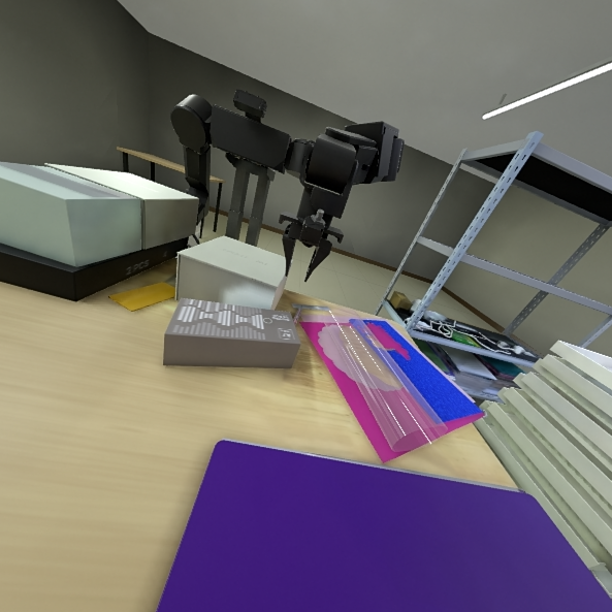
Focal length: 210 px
The grey-brown paper box located at x=261, y=341 has a depth from the camera of 13 inches.
Looking through the camera, the magenta card sheet located at x=340, y=377 is about 15 inches away.
The distance from the camera to the clear plastic sleeve located at x=363, y=351 is 15 inches.
The picture puts the spot at x=172, y=346 at a depth of 11 inches.
